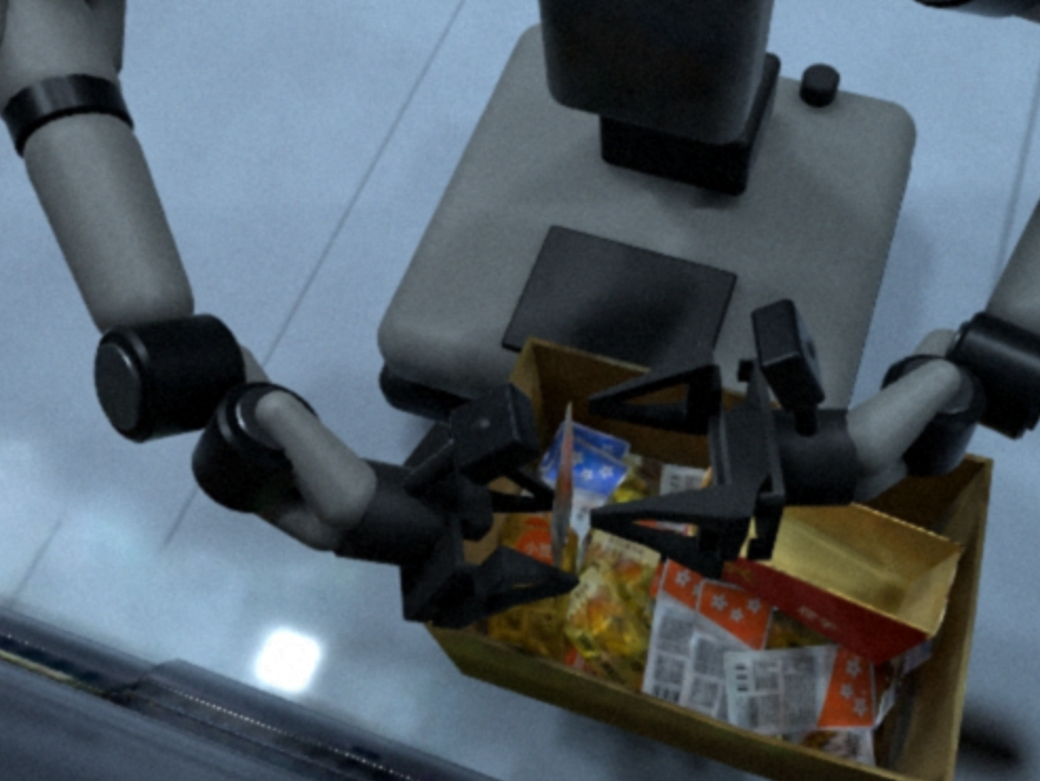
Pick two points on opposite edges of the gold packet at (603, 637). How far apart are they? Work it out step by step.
Real size ≈ 5.5 cm
Endpoints: (582, 656), (632, 613)
Size in the image = √((632 − 582)² + (656 − 613)²) = 66 px
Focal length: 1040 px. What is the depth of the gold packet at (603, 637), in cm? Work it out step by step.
Depth = focal length × real size / size in the image = 1040 × 5.5 / 66 = 86.7 cm
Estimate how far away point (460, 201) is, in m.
1.10
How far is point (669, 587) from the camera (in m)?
0.86
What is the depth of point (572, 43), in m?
0.79
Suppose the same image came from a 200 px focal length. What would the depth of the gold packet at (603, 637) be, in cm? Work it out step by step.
Depth = focal length × real size / size in the image = 200 × 5.5 / 66 = 16.7 cm
